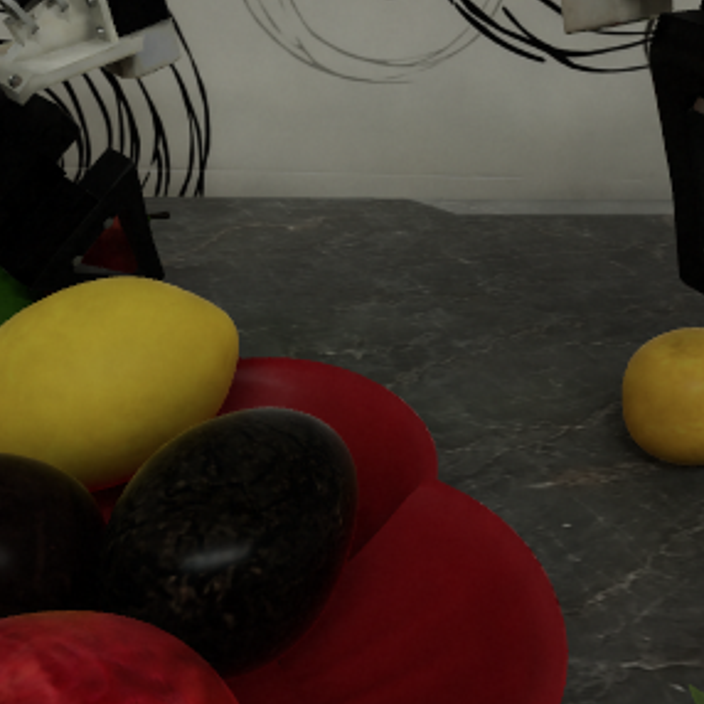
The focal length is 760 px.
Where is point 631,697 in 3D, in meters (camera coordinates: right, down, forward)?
(0.079, 0.097, 0.220)

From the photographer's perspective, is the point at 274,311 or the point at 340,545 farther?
the point at 274,311

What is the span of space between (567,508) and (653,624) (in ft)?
0.175

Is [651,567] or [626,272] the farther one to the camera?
[626,272]

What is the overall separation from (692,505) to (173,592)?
206 mm

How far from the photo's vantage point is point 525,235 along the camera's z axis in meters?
0.522

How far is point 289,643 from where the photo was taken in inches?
7.44

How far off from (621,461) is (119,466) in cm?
19.8

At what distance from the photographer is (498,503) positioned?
0.286 metres

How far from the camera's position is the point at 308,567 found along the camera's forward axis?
184 mm

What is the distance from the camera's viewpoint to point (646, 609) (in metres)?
0.247

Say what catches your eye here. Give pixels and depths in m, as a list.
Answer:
- dark avocado [254,515]: 0.179 m
- yellow pear [690,409]: 0.284 m

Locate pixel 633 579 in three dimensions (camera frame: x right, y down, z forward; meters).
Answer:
(0.094, 0.075, 0.258)

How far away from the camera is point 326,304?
0.418 meters

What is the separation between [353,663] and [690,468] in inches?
6.87

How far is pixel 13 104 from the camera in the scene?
32.0 centimetres

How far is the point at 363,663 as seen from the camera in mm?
205

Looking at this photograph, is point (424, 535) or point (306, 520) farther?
point (424, 535)
